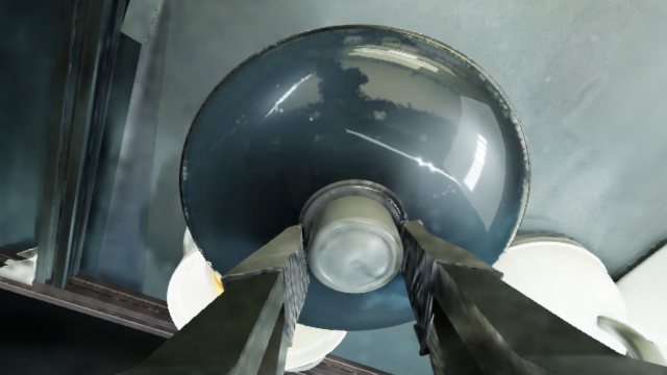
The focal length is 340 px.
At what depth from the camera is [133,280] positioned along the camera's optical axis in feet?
0.929

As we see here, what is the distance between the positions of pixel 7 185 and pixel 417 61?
298 mm

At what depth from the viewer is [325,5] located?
0.185 metres

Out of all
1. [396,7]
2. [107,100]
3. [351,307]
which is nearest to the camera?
[351,307]

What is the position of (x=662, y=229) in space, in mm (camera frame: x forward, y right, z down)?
(252, 243, 31)

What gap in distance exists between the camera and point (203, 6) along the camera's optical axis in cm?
18.6

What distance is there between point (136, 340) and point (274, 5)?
28.1 centimetres

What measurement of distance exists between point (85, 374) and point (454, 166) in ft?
0.971

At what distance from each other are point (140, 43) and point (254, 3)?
72mm

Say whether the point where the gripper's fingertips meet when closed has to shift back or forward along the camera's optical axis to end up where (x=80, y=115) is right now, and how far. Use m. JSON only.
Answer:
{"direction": "forward", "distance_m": 0.089}

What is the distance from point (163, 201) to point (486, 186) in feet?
0.726

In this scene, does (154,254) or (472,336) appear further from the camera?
(154,254)

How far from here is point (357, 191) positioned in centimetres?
9.8

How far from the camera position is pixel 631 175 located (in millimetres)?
231

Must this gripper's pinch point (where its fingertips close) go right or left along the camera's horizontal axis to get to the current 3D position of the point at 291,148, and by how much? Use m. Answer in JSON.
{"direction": "left", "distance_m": 0.018}

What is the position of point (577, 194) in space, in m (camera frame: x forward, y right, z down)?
(0.239, 0.171, 0.005)

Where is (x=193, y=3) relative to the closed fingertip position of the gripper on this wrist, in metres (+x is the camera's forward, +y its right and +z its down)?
(0.078, -0.082, -0.118)

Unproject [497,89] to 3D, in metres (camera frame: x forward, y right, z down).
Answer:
(0.094, 0.045, -0.027)

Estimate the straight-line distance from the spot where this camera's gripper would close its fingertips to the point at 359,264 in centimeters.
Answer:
1.4

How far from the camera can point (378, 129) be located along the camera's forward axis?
92mm

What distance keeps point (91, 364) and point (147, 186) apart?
141 millimetres

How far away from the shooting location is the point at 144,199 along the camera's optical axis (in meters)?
0.246

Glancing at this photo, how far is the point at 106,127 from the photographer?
221mm

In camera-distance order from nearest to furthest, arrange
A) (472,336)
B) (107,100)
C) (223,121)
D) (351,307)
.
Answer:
(472,336) < (223,121) < (351,307) < (107,100)

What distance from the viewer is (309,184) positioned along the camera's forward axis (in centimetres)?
10.0

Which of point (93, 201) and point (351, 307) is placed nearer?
point (351, 307)

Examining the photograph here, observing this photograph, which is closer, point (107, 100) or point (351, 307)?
point (351, 307)
